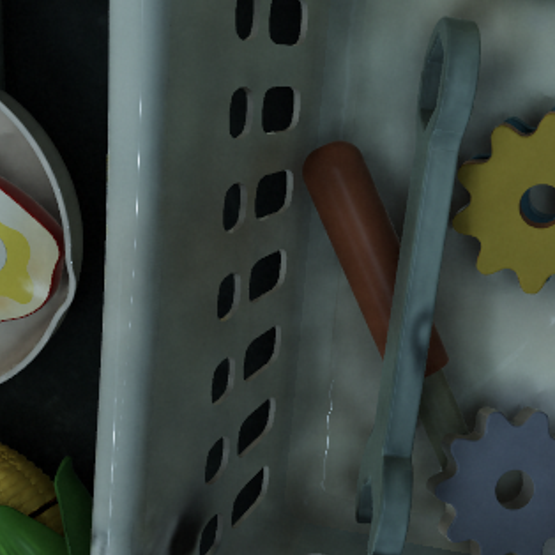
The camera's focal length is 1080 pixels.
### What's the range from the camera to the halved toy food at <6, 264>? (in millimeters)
373

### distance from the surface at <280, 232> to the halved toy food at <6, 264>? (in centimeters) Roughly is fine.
10

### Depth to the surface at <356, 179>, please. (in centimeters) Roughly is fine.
34

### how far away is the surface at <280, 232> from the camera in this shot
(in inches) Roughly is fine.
13

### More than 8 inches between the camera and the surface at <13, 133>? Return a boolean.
True

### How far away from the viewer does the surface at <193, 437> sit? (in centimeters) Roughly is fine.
30

